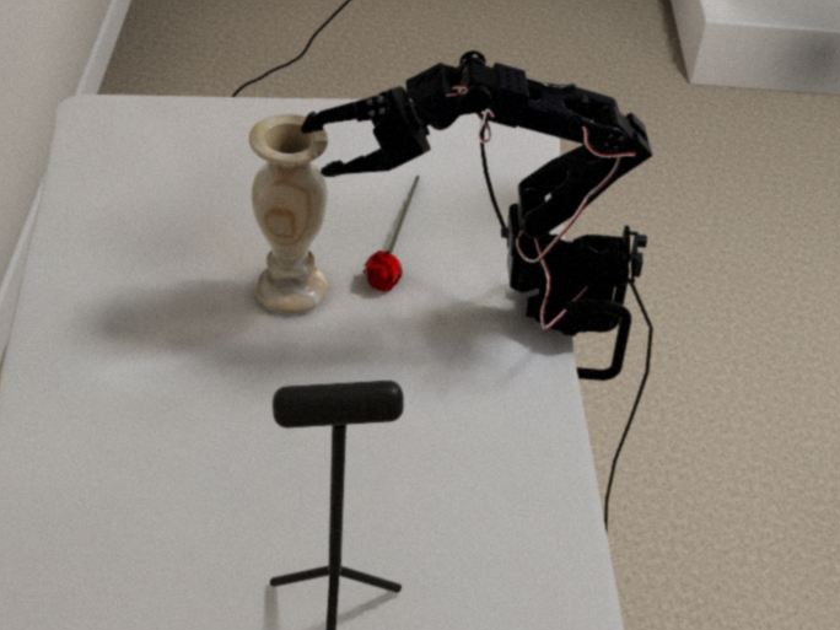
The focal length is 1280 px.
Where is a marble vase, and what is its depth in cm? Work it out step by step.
Position in the image: (286, 203)
Opposite edges: (254, 214), (325, 214)
Size in pixels = 325 - 254 = 71 px
Real size ≈ 6.8 cm
Distance from the camera = focal length * real size / size in pixels = 1280 * 6.8 / 71 = 122.6 cm
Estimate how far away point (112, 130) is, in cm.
150.6
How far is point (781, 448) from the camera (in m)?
2.290
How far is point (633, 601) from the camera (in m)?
2.028
